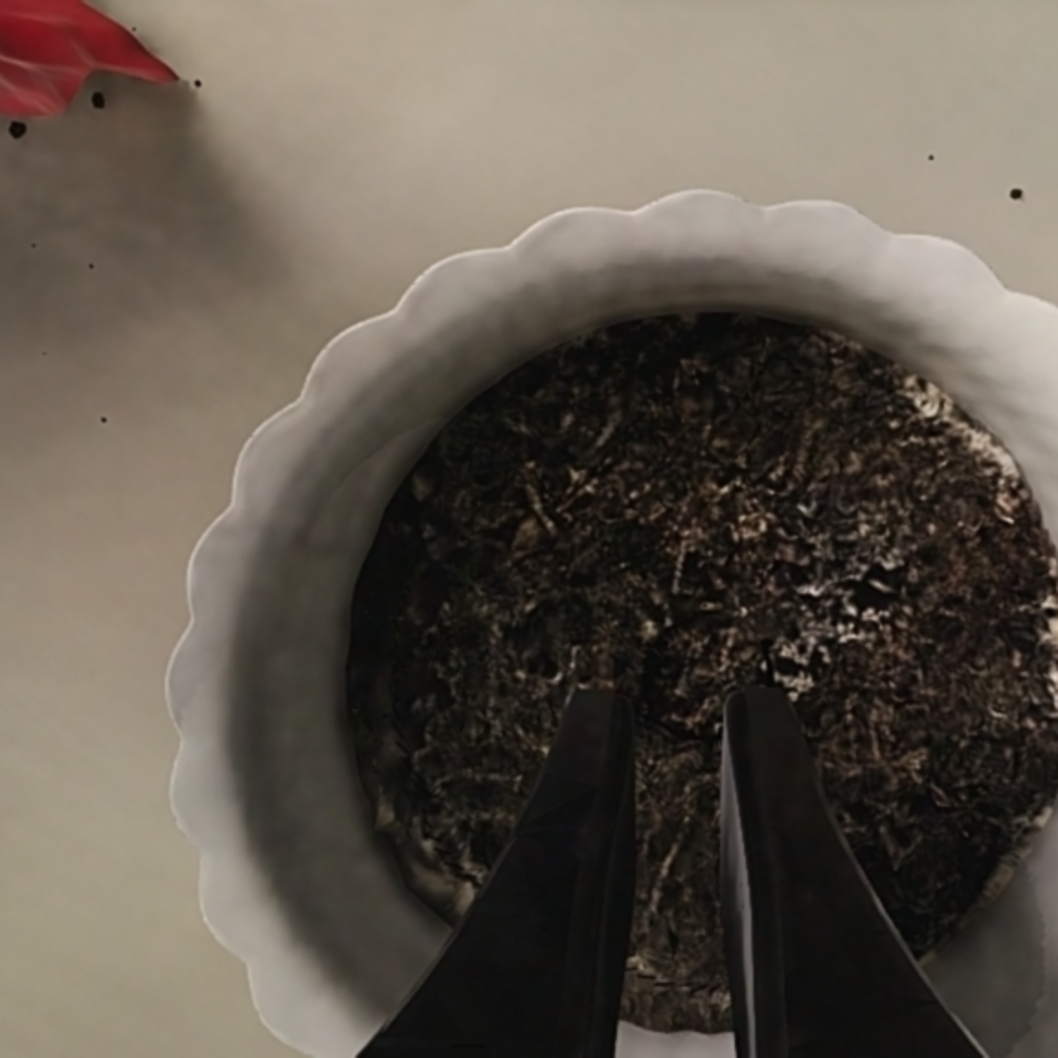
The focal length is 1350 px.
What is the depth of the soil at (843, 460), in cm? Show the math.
Real span ≈ 1.8 cm
Edge pixels: (764, 424), (888, 481)
Span in the image = √((888 − 764)² + (481 − 424)²) = 136 px
Distance from the camera = focal length × real span / span in the image = 1350 × 1.8 / 136 = 17.9 cm
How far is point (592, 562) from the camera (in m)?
0.183
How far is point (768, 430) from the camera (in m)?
0.179
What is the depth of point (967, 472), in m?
0.177
